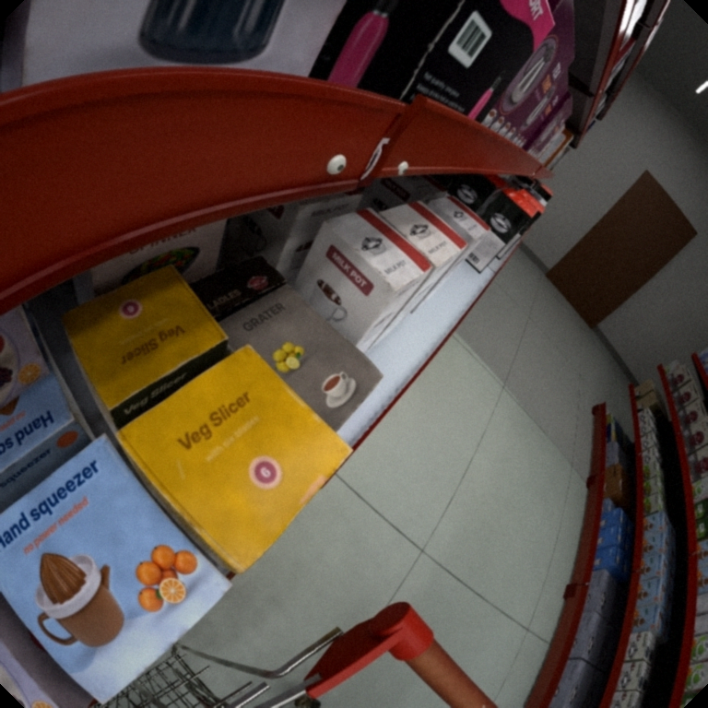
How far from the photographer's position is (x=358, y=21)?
0.342ft

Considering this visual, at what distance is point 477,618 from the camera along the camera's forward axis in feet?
3.396

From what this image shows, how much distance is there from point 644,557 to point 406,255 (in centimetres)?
194.2

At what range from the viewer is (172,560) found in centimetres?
14.6

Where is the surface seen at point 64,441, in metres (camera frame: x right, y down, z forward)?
(-0.196, 0.059, 0.160)

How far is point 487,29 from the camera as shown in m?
0.103

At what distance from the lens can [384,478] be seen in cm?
126.2

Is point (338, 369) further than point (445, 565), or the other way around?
point (445, 565)

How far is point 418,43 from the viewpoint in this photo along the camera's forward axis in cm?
10.0

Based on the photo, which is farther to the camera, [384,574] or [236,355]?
[384,574]

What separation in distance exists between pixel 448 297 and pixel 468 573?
118.1cm

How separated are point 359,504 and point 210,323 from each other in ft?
3.618

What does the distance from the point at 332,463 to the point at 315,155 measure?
184 mm

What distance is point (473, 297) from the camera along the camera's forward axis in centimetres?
78.6

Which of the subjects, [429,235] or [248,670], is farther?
[429,235]

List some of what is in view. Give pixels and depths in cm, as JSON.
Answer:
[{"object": "yellow slicer box", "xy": [247, 486], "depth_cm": 18.2}, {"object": "wire shopping cart", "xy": [436, 665], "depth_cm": 14.7}, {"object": "blue squeezer box", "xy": [101, 532], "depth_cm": 13.3}]

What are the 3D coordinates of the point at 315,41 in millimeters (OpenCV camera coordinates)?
(-17, -142, 104)

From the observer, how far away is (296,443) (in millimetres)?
213
